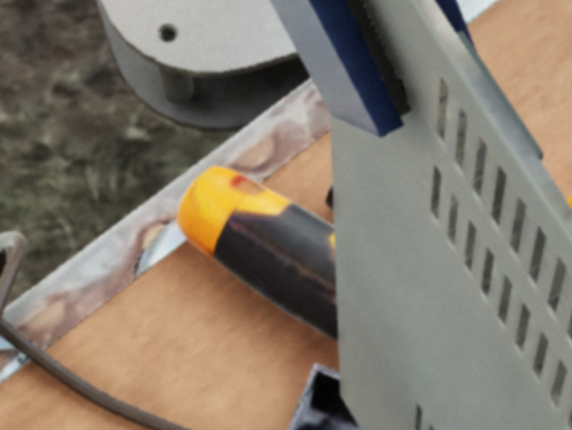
I'd like to know which is nearer the camera: the spot at <236, 21> or the large orange black screwdriver at <283, 256>. Answer in JSON.
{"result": "large orange black screwdriver at <283, 256>"}
From this vantage point, how far off is the spot at <290, 286>? (Unit: centimetres) Answer in JSON.
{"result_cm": 65.3}
Seen from the camera, which is farther off, the spot at <349, 306> or the spot at <490, 233>? Answer in JSON.
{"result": "spot at <349, 306>"}
Which one is closer up, the spot at <92, 390> or the spot at <175, 8>? Answer in JSON.
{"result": "spot at <92, 390>"}
Could you estimate how far the spot at <461, 141> is from the camera? (Unit: centimetres) Answer in JSON.
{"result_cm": 31.2}
how far is it the large orange black screwdriver at <283, 256> to the spot at <461, 141>
(Unit: centimetres) Answer in JSON.
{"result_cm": 34.2}
How far is the spot at <490, 233> from the spot at <175, 8>? (Unit: centimetres) Answer in JSON.
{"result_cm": 109.6}
